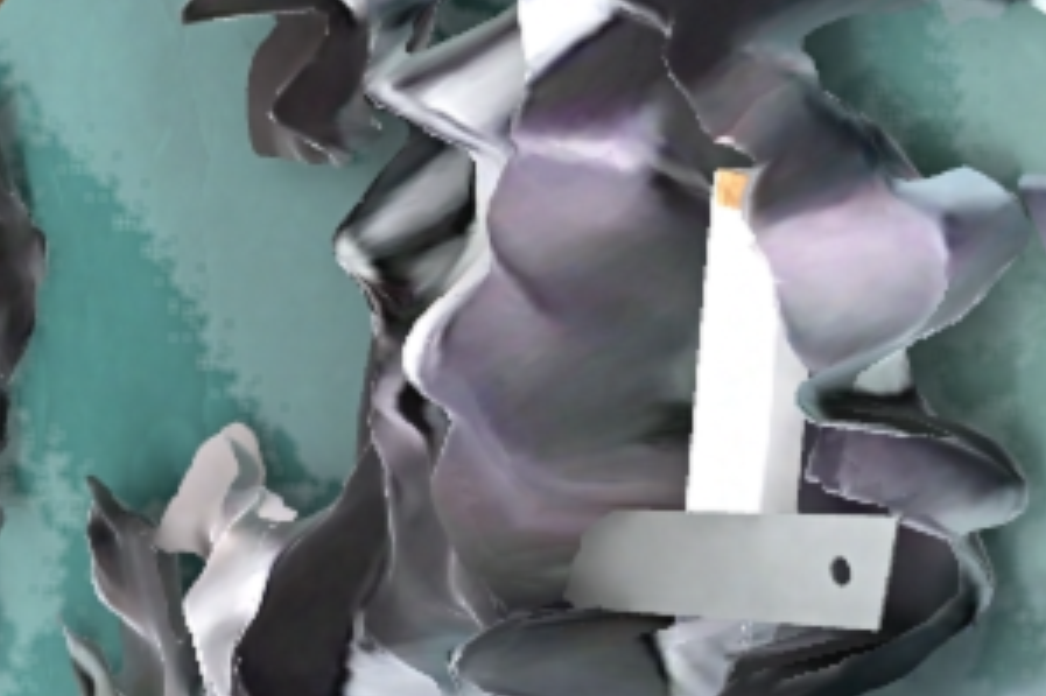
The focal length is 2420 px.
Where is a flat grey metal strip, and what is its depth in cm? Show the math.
Pixel: (708, 554)
Edges: (729, 618), (732, 511)
Size in the image = √((732 - 729)² + (618 - 511)²) = 107 px
Real size ≈ 1.8 cm
Depth = focal length · real size / size in the image = 2420 · 1.8 / 107 = 40.7 cm
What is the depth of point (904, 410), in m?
0.378
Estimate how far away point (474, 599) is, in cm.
45.7
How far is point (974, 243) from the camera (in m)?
0.377
